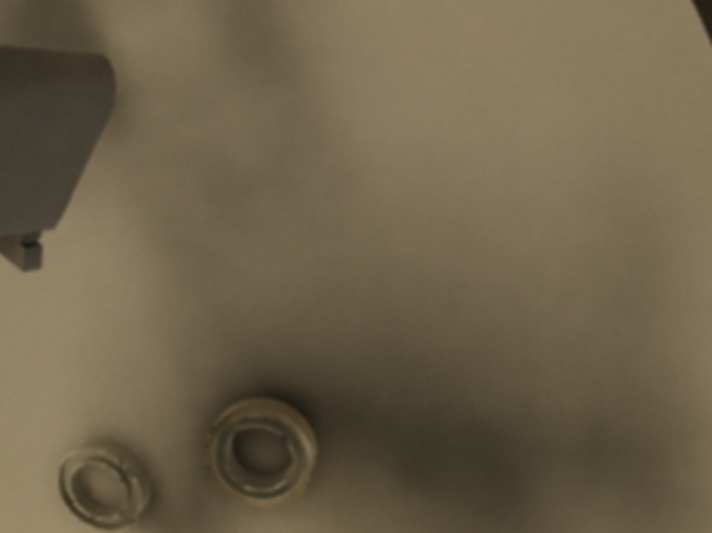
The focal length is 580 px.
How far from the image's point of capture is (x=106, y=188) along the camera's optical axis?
0.204 m

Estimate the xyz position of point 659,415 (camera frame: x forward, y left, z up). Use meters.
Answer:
(0.209, -0.125, -0.054)

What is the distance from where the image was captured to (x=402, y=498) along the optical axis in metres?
0.213

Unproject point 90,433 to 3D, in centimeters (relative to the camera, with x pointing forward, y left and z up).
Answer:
(21.3, 10.9, -6.7)

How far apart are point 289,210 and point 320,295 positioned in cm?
3.2

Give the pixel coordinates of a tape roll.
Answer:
(273,409)

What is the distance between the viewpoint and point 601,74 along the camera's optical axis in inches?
7.79

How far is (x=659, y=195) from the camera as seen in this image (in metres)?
0.202

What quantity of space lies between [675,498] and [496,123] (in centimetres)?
17.1

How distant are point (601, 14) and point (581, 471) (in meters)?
0.176

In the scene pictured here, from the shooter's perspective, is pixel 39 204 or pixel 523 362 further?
pixel 523 362

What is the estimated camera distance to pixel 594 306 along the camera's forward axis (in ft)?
0.675

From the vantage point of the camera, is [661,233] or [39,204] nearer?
[39,204]

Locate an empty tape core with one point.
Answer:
(132,467)

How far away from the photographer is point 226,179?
0.203 metres

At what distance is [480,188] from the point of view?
20.3 centimetres

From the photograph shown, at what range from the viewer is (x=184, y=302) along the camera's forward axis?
207 millimetres

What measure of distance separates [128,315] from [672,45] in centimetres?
23.7
